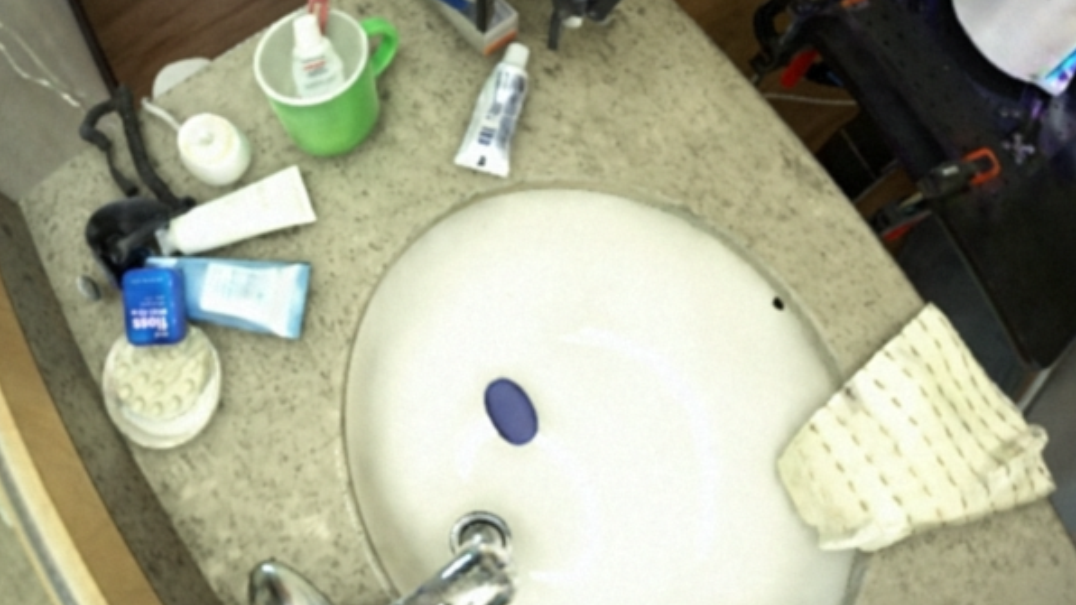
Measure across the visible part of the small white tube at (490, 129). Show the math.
True span ≈ 8.2 cm
Opposite edges: (480, 169), (509, 63)
Span in pixels = √((509 − 480)² + (169 − 63)²) = 110 px
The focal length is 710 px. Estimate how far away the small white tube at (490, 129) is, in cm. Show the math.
Depth = focal length × true span / span in pixels = 710 × 8.2 / 110 = 52.9 cm
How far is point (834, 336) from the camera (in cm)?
48.7
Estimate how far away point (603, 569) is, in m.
0.561
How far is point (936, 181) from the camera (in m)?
0.541
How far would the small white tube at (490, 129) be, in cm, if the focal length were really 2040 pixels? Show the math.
Depth = focal length × true span / span in pixels = 2040 × 8.2 / 110 = 152.1 cm
